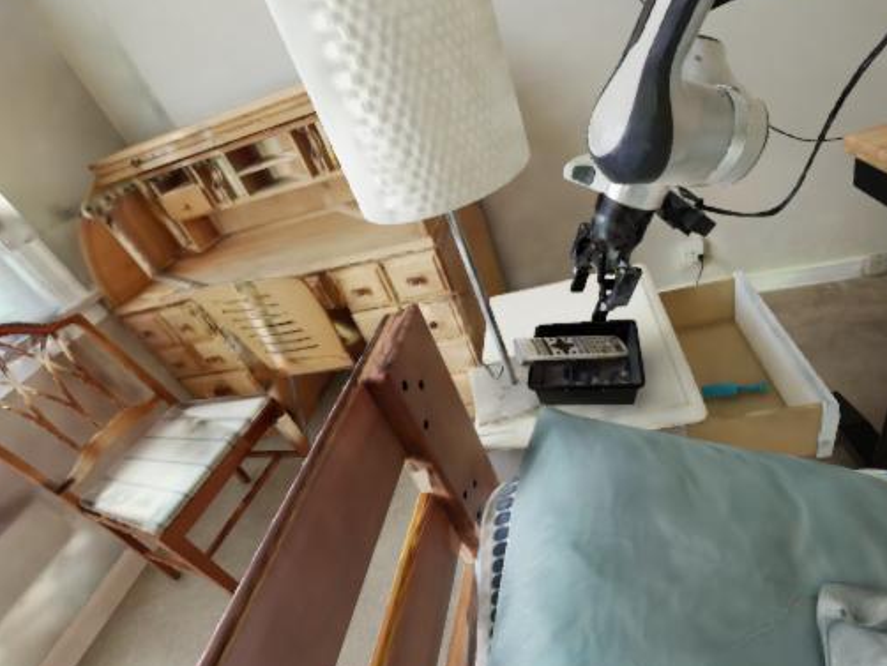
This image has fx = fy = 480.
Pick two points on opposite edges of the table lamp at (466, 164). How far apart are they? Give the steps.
Actual size ≈ 20.3 cm
Endpoints: (362, 211), (526, 137)
Apparent size = sqrt((526 - 362)^2 + (211 - 137)^2) = 180 px
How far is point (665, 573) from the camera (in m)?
0.485
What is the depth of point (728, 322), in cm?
105.0
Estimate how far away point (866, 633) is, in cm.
38.6
